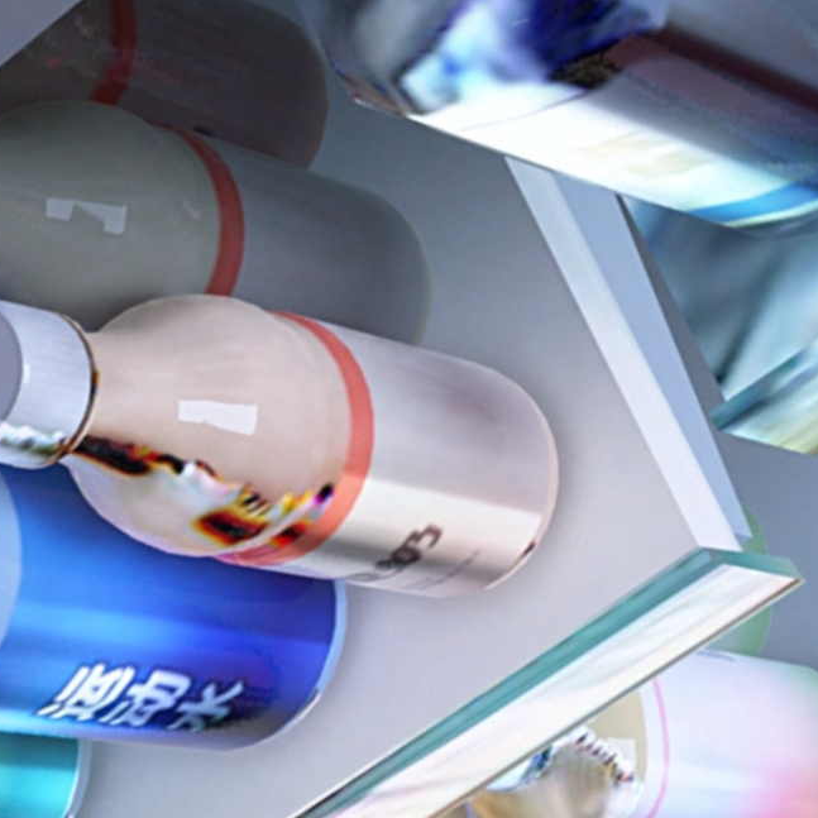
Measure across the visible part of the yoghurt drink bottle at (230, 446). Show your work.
Real size ≈ 5.2 cm
Edges: (211, 556), (255, 306)
Size in pixels = √((255 - 211)² + (556 - 306)²) = 254 px
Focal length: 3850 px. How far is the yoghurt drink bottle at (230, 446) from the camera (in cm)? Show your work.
Distance = focal length · real size / size in pixels = 3850 · 5.2 / 254 = 78.8 cm
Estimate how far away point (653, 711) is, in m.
1.072
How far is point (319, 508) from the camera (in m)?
0.807
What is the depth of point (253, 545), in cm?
80.8
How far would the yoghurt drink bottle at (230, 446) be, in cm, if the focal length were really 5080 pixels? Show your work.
Distance = focal length · real size / size in pixels = 5080 · 5.2 / 254 = 104.0 cm
